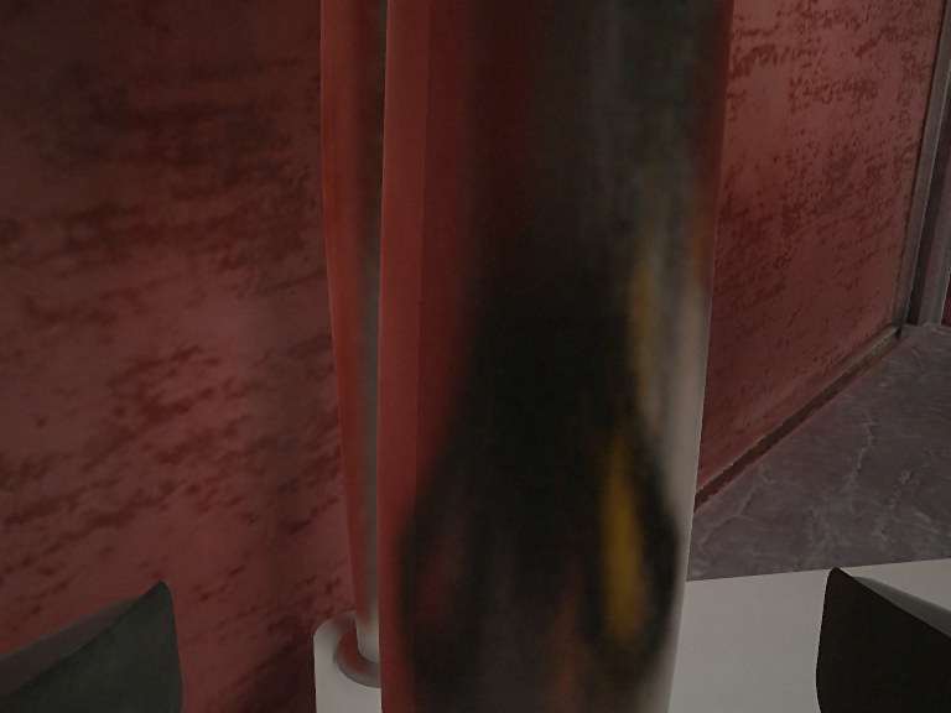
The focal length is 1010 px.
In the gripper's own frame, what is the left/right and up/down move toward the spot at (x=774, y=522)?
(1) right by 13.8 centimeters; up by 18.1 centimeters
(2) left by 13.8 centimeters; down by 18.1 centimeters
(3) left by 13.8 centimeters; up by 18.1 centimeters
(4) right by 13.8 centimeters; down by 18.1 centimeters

4

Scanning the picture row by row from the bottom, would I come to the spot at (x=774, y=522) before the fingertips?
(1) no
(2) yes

1

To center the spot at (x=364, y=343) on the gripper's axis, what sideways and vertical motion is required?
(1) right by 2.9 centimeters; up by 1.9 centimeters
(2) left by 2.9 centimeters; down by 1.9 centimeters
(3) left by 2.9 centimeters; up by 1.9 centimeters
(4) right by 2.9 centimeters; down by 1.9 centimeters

2

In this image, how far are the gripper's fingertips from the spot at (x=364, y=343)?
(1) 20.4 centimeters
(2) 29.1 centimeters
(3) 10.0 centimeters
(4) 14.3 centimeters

4

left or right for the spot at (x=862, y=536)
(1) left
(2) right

2

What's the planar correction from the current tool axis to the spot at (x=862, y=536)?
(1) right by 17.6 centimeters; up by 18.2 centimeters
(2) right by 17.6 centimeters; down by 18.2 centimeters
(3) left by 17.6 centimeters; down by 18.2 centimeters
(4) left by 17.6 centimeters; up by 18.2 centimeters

2

